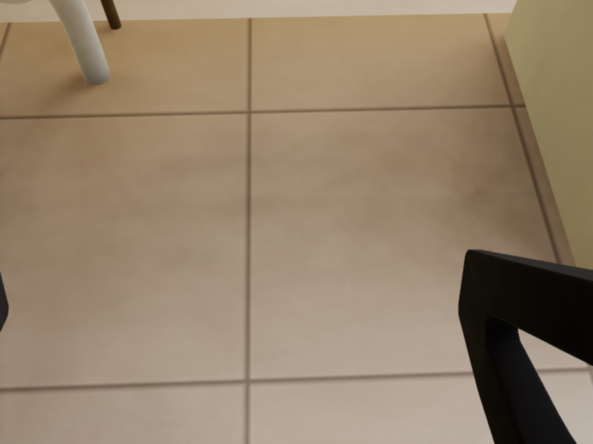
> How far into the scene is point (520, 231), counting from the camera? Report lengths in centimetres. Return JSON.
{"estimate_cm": 78.6}
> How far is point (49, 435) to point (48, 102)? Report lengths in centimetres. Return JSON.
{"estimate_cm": 52.7}
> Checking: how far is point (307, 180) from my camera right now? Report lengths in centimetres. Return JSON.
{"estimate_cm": 82.6}
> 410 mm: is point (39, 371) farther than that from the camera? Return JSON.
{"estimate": true}
